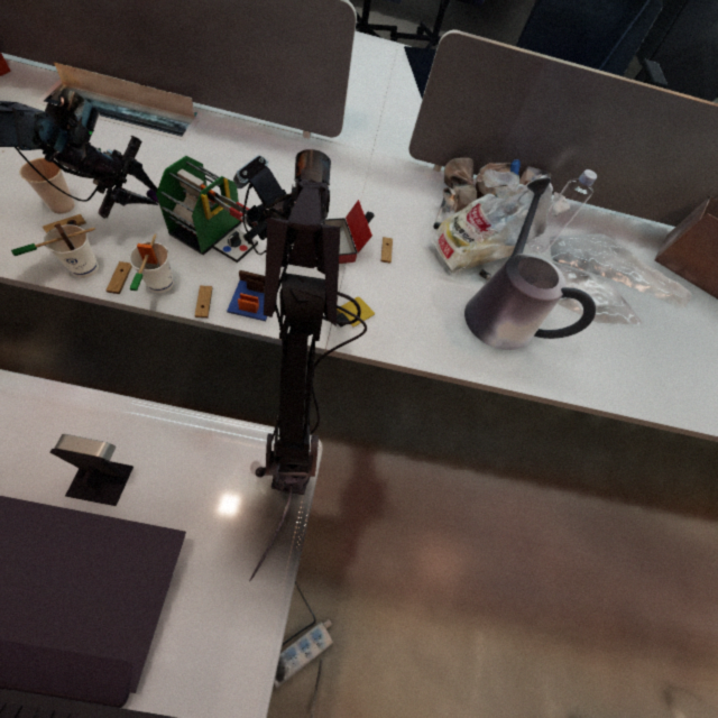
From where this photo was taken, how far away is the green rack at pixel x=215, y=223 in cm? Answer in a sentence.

It's roughly 89.9 centimetres from the lens.

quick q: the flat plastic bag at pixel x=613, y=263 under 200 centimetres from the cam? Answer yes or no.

yes

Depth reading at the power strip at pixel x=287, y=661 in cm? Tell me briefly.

Roughly 116.7 centimetres from the viewpoint.

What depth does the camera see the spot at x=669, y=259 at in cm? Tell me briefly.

About 114.9 centimetres from the camera.

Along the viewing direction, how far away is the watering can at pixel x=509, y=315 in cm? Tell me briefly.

Maybe 84.3 centimetres.

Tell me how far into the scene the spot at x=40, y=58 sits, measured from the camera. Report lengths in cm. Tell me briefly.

Looks like 111.2 centimetres.

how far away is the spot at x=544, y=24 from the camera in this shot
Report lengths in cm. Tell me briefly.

Roughly 164.0 centimetres.

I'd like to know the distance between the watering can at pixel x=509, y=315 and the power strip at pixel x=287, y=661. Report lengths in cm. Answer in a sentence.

They're about 114.8 centimetres apart.

